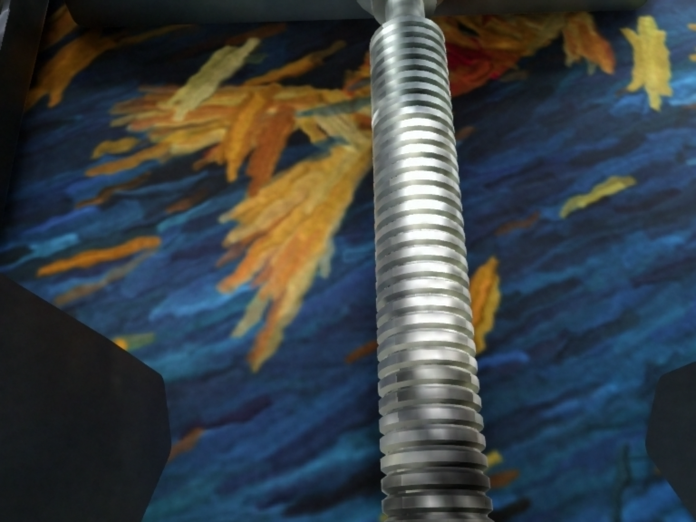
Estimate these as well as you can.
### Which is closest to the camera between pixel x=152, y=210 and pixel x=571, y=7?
Pixel x=152, y=210.

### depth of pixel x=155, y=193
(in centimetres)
~13.2 cm.

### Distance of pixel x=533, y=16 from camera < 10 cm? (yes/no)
No.

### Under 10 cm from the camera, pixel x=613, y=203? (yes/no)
No.

